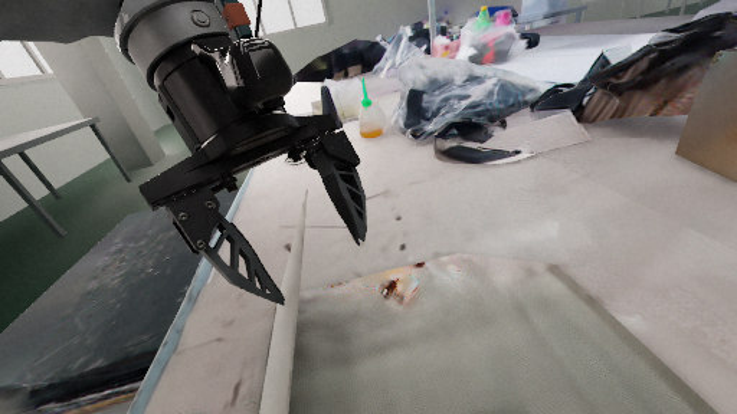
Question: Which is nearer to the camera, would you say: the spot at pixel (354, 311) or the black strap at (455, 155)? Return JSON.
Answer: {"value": "spot at pixel (354, 311)"}

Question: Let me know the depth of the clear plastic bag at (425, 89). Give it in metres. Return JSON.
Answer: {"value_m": 0.822}

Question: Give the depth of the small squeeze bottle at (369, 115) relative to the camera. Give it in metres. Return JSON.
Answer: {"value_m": 0.772}

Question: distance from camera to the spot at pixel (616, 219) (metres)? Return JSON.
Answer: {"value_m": 0.361}

